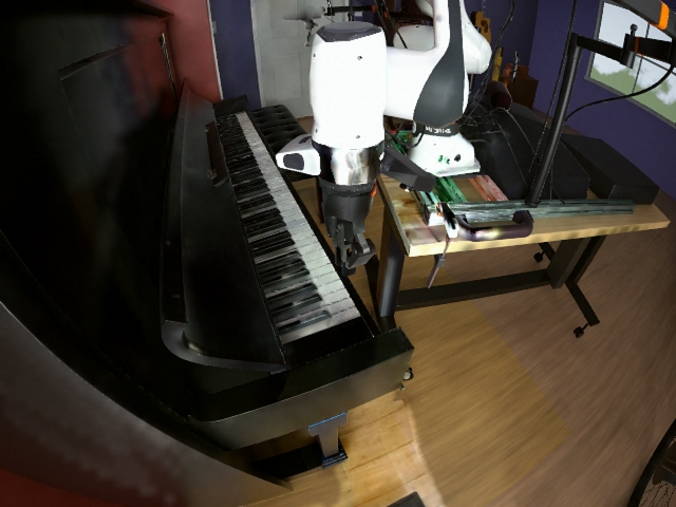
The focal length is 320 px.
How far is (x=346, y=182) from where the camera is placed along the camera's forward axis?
14.03 inches

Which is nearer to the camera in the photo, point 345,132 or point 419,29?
point 345,132

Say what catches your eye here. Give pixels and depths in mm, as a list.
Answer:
- piano keyboard lid (217, 265): 471 mm

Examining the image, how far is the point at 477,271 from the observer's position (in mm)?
1625

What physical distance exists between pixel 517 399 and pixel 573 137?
1.119 metres

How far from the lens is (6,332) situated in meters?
0.110

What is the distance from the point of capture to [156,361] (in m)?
0.293

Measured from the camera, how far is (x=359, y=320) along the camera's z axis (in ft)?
1.729

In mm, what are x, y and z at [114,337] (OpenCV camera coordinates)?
(-190, 71, 217)

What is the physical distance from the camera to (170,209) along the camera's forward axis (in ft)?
1.330

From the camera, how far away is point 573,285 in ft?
4.396

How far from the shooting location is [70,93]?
21.5 cm

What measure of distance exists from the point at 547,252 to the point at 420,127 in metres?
1.293

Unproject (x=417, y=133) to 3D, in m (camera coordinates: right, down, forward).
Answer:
(0.213, -0.320, 0.788)

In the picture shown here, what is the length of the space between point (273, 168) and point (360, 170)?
643 mm

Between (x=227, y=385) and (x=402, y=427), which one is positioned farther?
(x=402, y=427)

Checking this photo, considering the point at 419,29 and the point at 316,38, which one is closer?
the point at 316,38

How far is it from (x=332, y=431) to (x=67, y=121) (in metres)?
0.707
